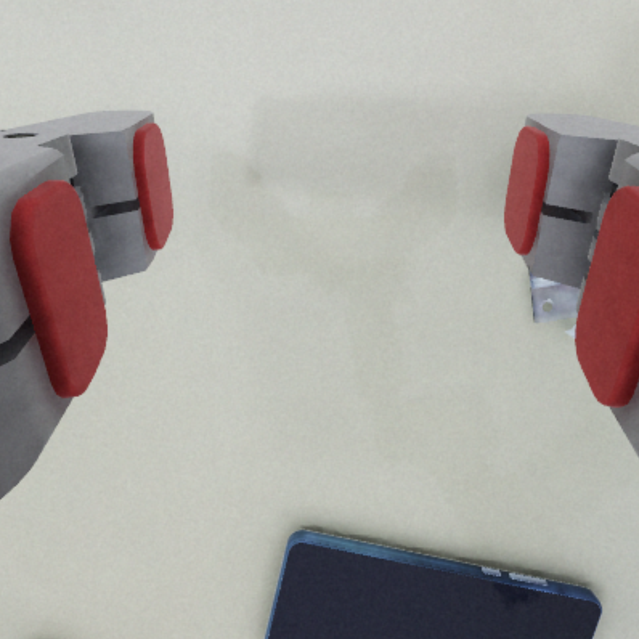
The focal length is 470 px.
Pixel x=95, y=455 has a depth from the camera of 23.9cm.
Along the camera's viewing axis, pixel x=44, y=26 is 19.0cm out.
The distance from the camera to pixel x=162, y=607 is 26.0cm.
Looking through the camera, pixel x=368, y=636 is about 25.0cm away.
The camera depth at pixel x=240, y=28 is 18.8cm.
In the real scene, pixel x=463, y=227 and pixel x=44, y=26 are separated by 19.9cm, point to point.
Looking through the camera, pixel x=440, y=101 is about 19.3cm away.
